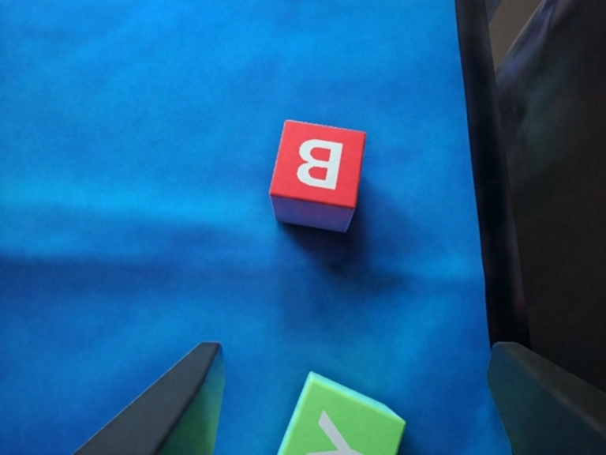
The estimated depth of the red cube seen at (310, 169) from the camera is 13 cm.
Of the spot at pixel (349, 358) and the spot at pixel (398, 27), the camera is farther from the spot at pixel (398, 27).
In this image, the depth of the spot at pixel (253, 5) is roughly 19 cm.
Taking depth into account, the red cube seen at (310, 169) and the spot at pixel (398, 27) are 11 cm apart.
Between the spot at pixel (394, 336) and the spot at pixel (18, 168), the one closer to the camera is the spot at pixel (394, 336).
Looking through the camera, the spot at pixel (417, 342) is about 14 cm away.
